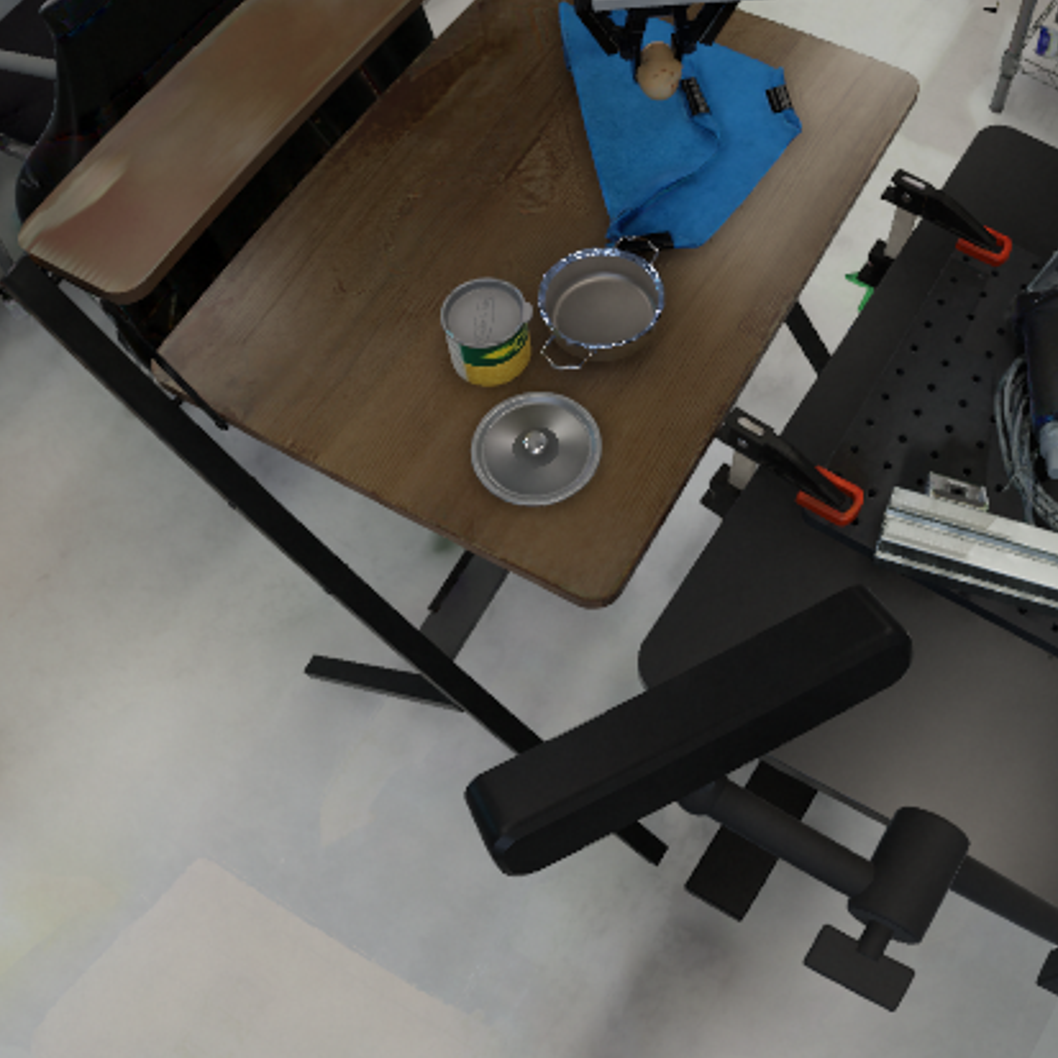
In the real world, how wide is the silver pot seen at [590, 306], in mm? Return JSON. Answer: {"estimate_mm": 99}
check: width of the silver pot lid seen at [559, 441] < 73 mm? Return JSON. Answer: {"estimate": false}
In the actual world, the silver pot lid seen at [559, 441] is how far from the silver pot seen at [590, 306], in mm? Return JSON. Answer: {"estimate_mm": 129}
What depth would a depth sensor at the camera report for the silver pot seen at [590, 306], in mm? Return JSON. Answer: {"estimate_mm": 953}
